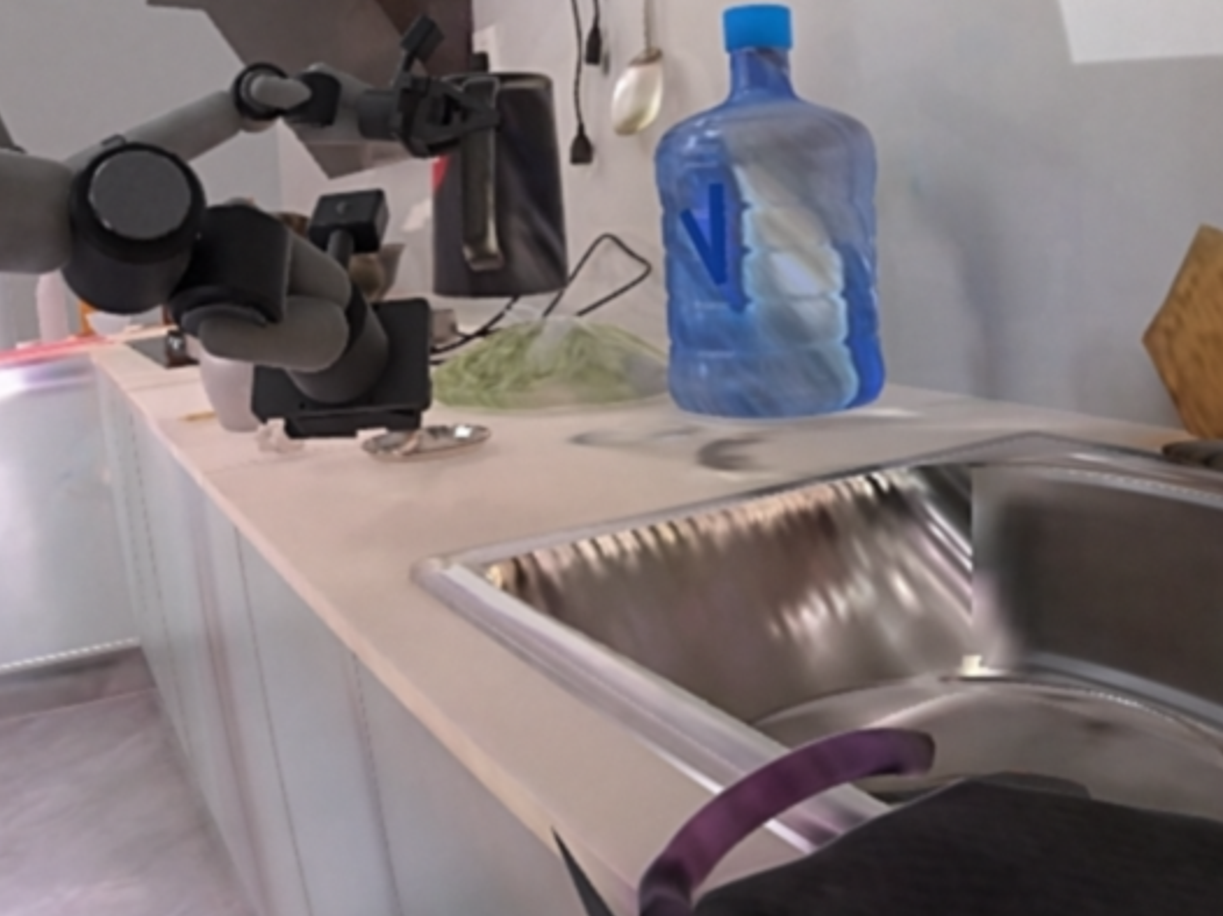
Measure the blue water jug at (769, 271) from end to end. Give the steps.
True span ≈ 30.2 cm
Edges: (760, 46), (776, 418)
Apparent span = √((776 − 760)² + (418 − 46)²) = 372 px
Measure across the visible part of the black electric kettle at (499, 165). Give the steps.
True span ≈ 24.2 cm
Edges: (499, 72), (499, 297)
Apparent span = 297 − 72 = 225 px
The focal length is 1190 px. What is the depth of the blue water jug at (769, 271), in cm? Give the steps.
Distance = focal length × true span ÷ apparent span = 1190 × 30.2 ÷ 372 = 96.6 cm
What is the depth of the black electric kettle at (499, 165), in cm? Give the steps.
Distance = focal length × true span ÷ apparent span = 1190 × 24.2 ÷ 225 = 128.0 cm
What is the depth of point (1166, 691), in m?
0.668
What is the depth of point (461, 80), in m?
1.199
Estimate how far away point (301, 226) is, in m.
2.178
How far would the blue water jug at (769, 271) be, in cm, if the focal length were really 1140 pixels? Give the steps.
Distance = focal length × true span ÷ apparent span = 1140 × 30.2 ÷ 372 = 92.5 cm
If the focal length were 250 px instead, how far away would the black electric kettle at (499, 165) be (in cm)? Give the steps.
Distance = focal length × true span ÷ apparent span = 250 × 24.2 ÷ 225 = 26.9 cm
